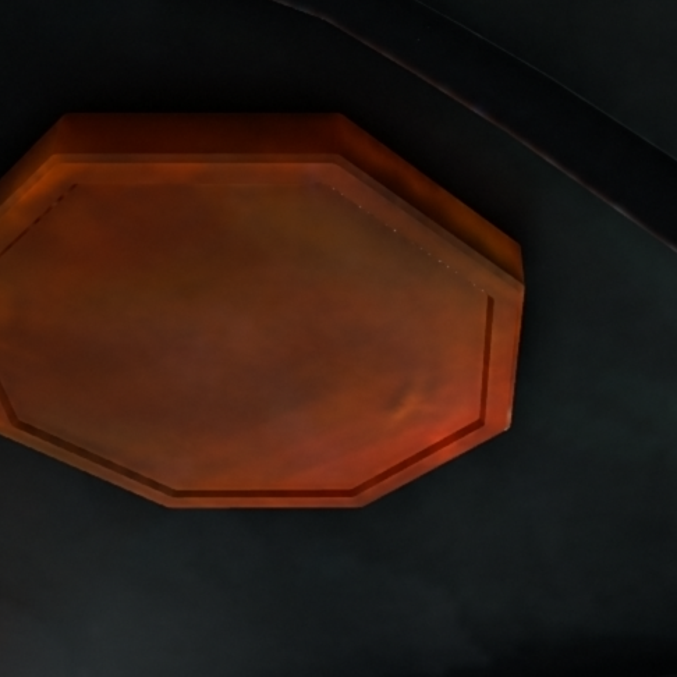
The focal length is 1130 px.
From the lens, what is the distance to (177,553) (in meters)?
0.179

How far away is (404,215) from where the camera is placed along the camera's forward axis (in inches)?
4.28

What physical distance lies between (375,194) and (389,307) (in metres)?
0.018

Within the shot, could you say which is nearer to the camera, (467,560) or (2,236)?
(2,236)

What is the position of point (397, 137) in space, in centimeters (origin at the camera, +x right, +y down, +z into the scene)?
(0.6, -2.0, 11.1)

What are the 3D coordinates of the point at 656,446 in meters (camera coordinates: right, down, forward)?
(0.043, 0.015, 0.152)

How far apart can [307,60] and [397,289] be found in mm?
27

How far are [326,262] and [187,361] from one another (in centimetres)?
2.3

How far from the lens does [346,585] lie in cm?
18.6

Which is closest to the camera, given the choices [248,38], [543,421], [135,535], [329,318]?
[248,38]

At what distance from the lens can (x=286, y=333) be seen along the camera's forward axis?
0.410ft

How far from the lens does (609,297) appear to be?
12.9 centimetres

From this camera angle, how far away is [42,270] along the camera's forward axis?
11.8cm

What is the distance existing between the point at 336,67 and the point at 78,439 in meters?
0.062

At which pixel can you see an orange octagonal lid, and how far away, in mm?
[326,322], 123 mm

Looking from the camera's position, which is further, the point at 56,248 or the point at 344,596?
the point at 344,596

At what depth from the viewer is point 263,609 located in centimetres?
19.3

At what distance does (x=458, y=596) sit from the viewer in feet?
0.618
